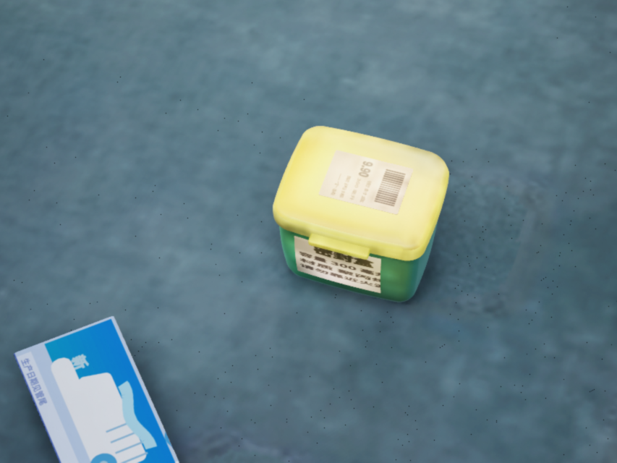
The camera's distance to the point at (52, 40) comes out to 90.6 cm.
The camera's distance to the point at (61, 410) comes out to 71.0 cm.
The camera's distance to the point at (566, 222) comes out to 81.2 cm.
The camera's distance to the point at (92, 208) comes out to 82.7 cm.
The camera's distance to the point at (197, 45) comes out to 90.0 cm.
